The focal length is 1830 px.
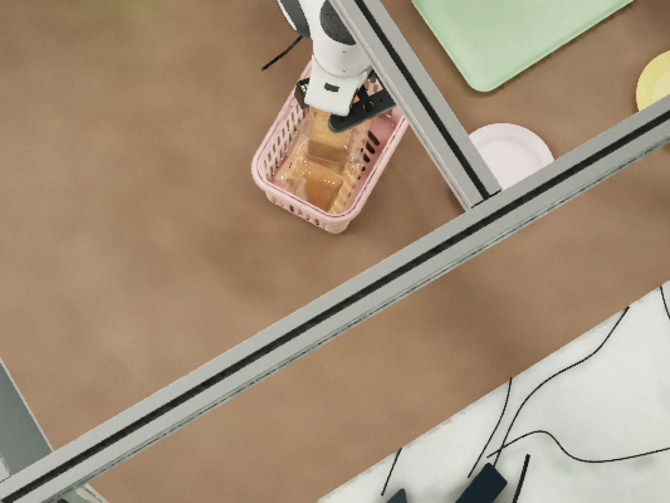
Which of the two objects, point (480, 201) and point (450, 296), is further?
point (450, 296)

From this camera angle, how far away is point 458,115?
3280 mm

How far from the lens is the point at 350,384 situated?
3156 millimetres

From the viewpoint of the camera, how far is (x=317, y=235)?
3221 mm

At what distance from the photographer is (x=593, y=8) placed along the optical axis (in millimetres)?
3329

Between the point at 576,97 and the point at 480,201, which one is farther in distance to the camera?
the point at 576,97

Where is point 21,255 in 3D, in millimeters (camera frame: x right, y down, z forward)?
(-551, 8, 3207)

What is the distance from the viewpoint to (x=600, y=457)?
313.6 cm

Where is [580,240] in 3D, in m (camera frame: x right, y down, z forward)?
(0.432, -0.019, 3.224)

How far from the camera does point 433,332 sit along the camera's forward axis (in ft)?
10.432

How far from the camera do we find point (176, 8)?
332.6 centimetres

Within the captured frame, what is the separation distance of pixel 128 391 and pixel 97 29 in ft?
2.200

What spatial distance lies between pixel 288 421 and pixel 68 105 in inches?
27.50

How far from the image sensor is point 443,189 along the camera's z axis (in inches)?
127.75

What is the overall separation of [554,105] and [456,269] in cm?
35.5

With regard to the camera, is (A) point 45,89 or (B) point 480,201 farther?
(A) point 45,89

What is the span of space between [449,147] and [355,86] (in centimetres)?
57.4
